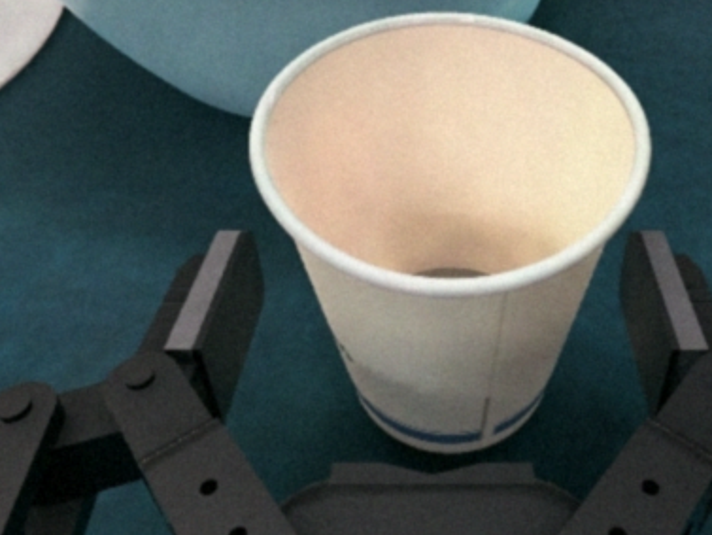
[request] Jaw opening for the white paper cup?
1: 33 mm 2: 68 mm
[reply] 2
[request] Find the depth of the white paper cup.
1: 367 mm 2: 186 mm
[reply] 2
